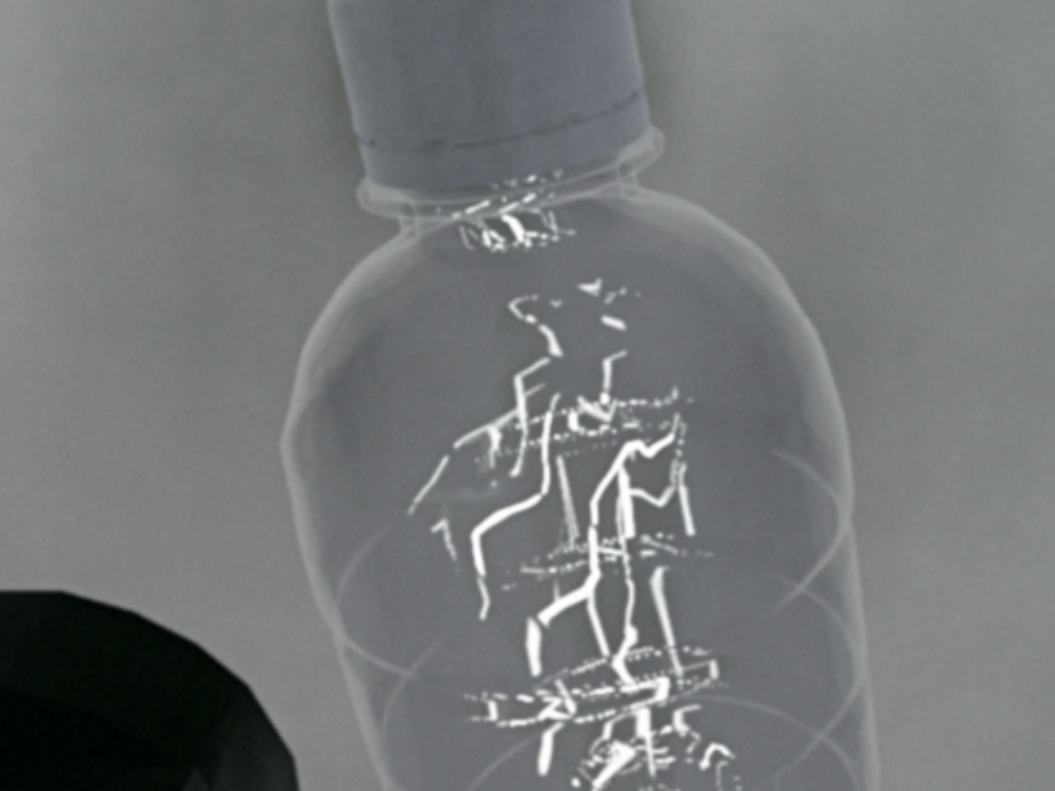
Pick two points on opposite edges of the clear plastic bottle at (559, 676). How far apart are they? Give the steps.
Actual size ~ 5.8 cm
Opposite edges: (357, 712), (863, 622)
Apparent size = sqrt((863 - 357)**2 + (712 - 622)**2) = 514 px
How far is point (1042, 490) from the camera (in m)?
0.200
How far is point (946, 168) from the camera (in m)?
0.178
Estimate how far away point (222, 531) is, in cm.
19.7
